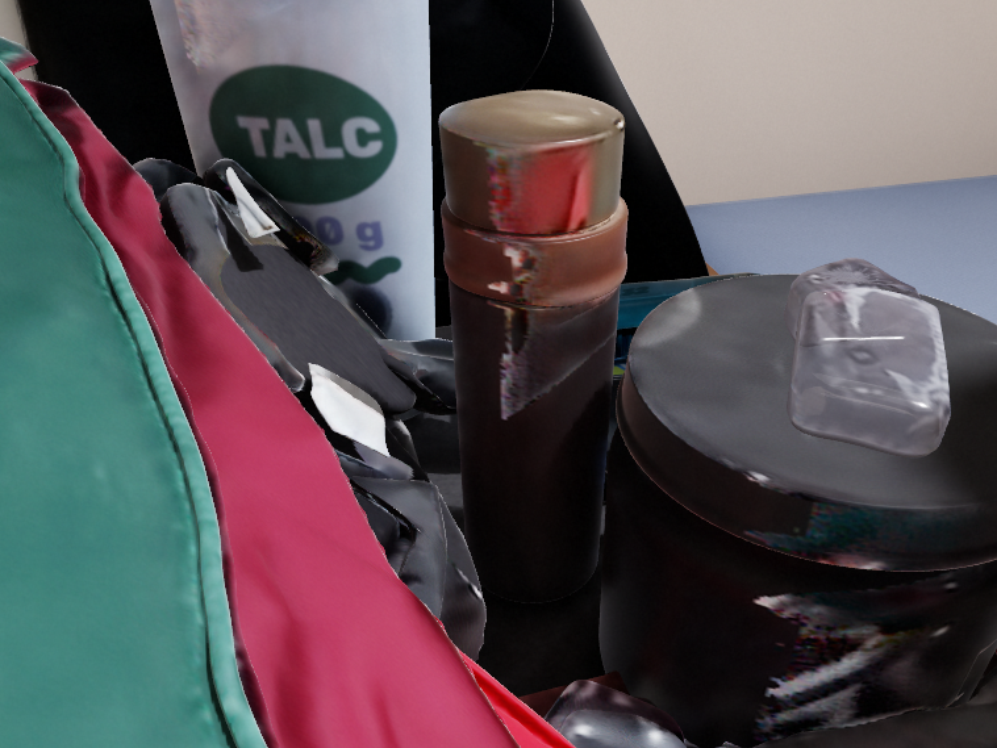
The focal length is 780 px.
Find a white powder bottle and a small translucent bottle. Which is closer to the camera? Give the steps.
White powder bottle: at (299, 25), depth ≈ 26.1 cm
Small translucent bottle: at (888, 393), depth ≈ 16.8 cm
Comparison: 16.8 < 26.1
Answer: small translucent bottle
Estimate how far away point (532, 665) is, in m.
0.278
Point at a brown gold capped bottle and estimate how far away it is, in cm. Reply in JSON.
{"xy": [543, 296], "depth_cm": 21.6}
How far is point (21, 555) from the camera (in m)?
0.130
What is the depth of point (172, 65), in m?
0.285
